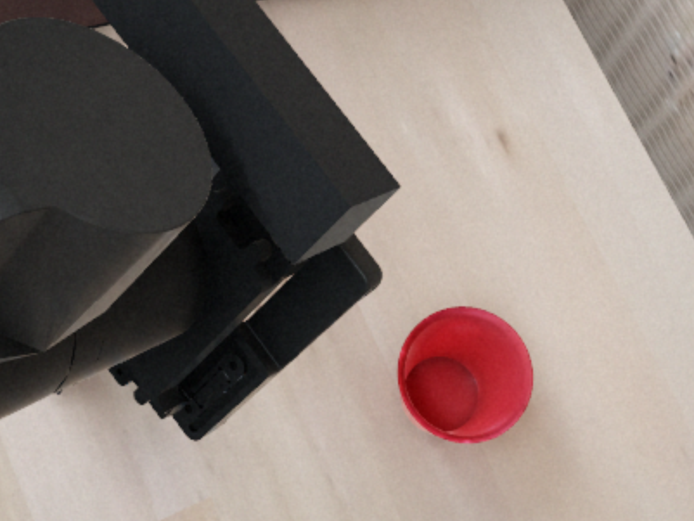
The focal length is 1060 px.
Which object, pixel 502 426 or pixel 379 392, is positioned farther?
pixel 379 392

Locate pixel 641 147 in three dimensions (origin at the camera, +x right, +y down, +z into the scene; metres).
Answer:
(0.203, -0.078, 0.726)

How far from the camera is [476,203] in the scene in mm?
703

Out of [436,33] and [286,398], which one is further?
[436,33]

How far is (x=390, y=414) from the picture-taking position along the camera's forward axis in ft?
2.167

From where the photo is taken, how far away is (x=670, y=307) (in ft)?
2.287

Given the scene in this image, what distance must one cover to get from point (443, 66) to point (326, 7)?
9.1 centimetres

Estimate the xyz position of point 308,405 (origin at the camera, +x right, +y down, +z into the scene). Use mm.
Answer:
(-24, 90, 657)

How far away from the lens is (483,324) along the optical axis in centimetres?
60.7

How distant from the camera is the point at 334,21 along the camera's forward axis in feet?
2.391

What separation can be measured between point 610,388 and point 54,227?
528mm

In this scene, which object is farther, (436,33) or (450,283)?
(436,33)

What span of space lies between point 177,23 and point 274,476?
0.419m

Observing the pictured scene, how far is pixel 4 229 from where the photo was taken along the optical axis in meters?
0.202

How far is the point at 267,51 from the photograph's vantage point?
0.276 m

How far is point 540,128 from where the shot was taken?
72.2 centimetres

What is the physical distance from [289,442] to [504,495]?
0.137 meters
